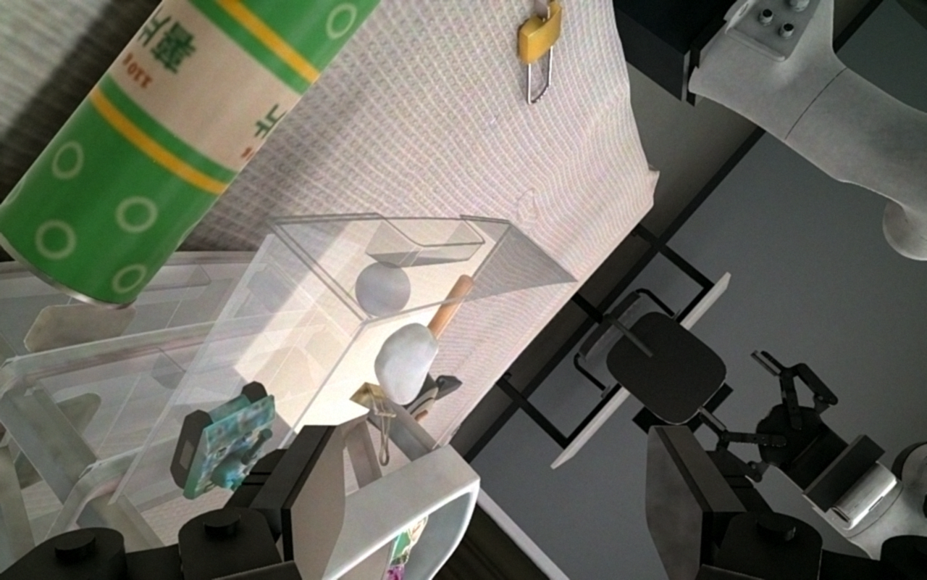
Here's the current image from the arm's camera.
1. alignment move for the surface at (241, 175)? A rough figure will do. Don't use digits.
fifteen centimetres left, four centimetres up
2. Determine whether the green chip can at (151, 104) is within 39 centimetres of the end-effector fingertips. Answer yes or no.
yes
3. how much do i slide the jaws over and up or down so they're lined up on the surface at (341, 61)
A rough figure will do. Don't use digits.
nine centimetres left, eleven centimetres up
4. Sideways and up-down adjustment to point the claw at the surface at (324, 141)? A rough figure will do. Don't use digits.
eleven centimetres left, six centimetres up
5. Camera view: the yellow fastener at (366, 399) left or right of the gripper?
left
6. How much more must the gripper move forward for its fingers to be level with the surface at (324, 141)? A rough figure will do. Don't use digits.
thirty-four centimetres
